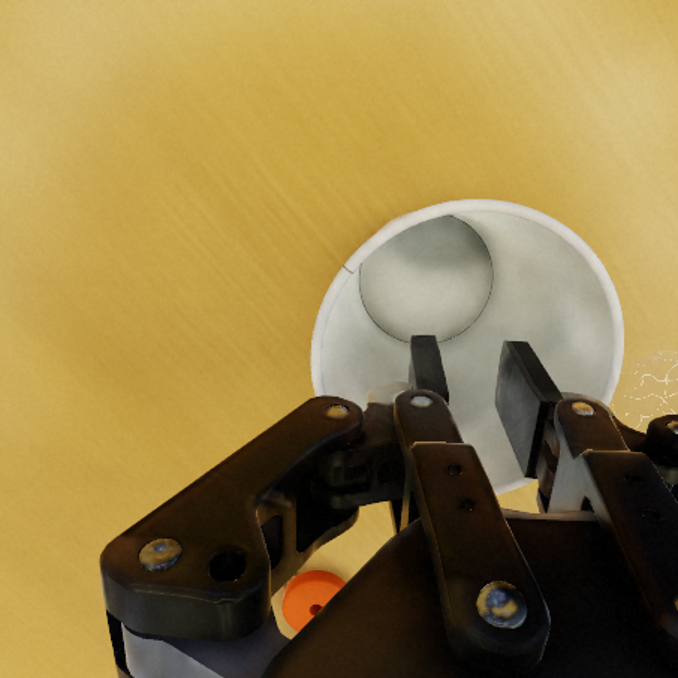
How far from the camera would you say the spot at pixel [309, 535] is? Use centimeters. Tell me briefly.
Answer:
11.9 centimetres from the camera.
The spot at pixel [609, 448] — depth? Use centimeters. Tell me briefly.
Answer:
Close to 10.9 centimetres.
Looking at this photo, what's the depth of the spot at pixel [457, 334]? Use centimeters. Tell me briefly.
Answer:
Depth: 26.6 centimetres.
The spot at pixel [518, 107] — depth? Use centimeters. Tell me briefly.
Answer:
About 24.1 centimetres.
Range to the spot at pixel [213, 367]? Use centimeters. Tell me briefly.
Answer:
About 28.2 centimetres from the camera.
